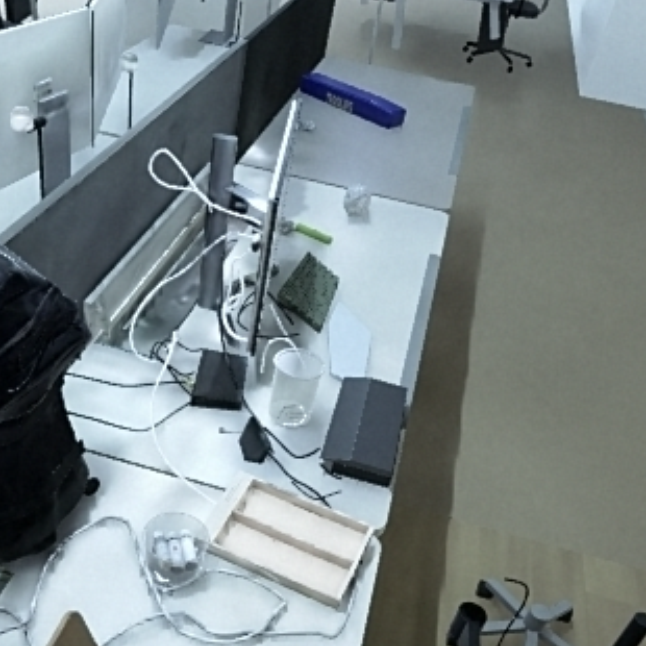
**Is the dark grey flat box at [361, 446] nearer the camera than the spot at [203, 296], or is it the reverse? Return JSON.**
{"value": "dark grey flat box at [361, 446]"}

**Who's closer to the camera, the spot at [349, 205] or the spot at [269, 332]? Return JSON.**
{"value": "spot at [269, 332]"}

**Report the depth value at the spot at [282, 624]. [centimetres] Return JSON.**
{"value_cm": 127}

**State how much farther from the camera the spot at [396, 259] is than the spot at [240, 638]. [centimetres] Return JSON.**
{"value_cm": 129}

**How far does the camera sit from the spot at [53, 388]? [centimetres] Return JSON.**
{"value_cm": 130}

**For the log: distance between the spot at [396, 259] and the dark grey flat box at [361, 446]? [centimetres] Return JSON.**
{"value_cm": 99}

